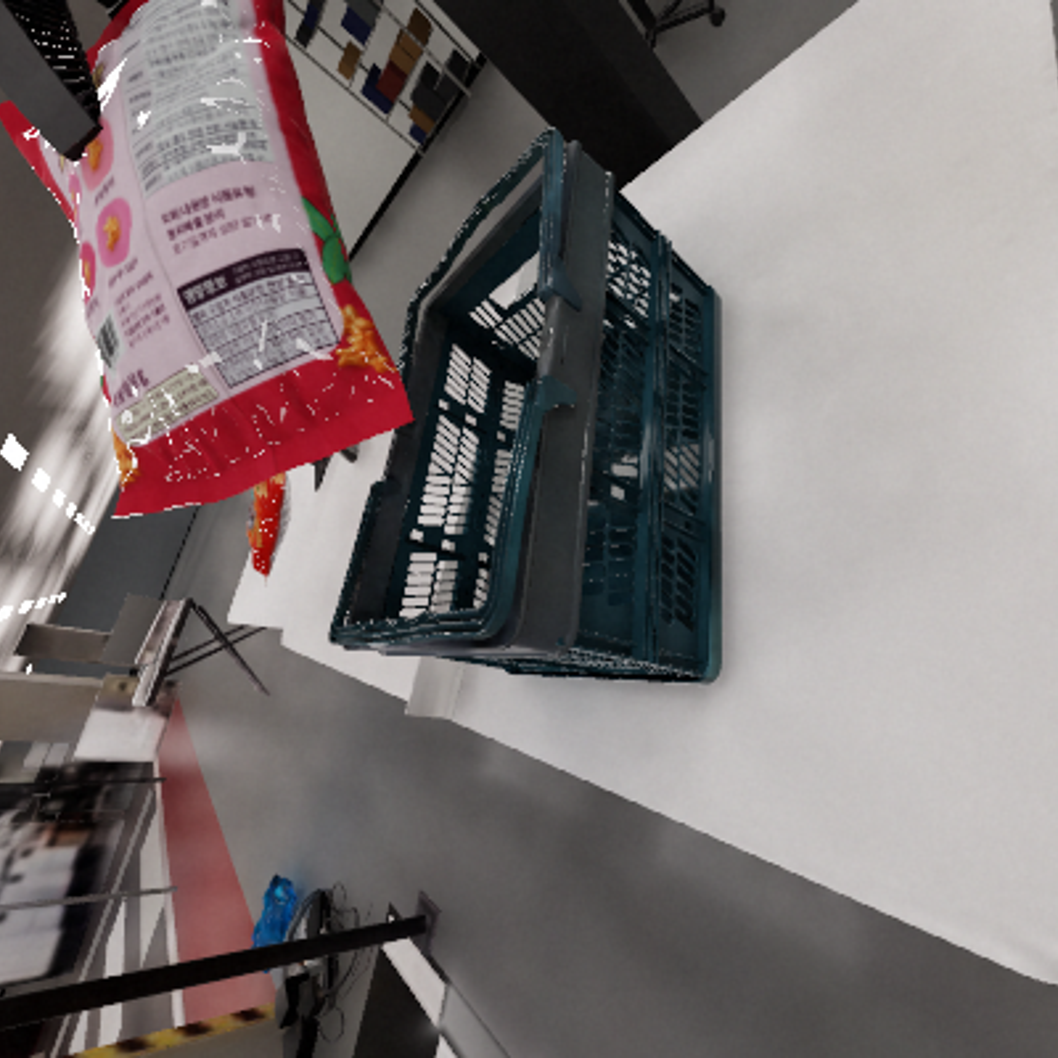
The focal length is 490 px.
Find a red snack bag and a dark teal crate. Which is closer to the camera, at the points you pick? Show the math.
Red snack bag: at (228, 382), depth ≈ 20.6 cm
Dark teal crate: at (593, 480), depth ≈ 25.4 cm
Depths: 20.6 < 25.4
Closer: red snack bag
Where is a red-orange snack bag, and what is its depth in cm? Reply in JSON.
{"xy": [263, 527], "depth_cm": 71.8}
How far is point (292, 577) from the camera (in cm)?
132.8
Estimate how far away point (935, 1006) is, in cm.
69.8
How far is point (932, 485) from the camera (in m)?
0.24
